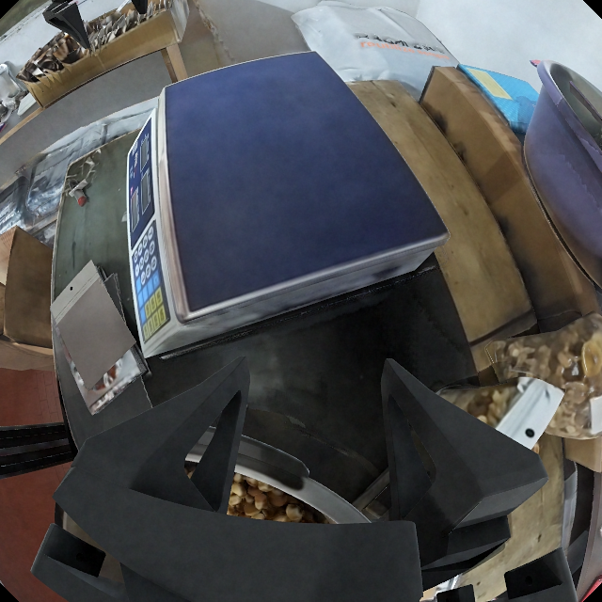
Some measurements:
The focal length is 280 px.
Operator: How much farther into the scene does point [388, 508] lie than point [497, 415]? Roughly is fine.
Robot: approx. 6 centimetres
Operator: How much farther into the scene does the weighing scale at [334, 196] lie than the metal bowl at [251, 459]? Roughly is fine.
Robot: approx. 6 centimetres
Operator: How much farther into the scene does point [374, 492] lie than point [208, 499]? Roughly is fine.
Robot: approx. 17 centimetres
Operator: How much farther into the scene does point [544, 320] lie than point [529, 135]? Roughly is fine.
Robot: approx. 6 centimetres
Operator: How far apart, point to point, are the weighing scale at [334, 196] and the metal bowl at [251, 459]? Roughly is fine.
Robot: approx. 20 centimetres
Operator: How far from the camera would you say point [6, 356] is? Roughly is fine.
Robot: approx. 50 centimetres
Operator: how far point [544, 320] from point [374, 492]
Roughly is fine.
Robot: approx. 34 centimetres
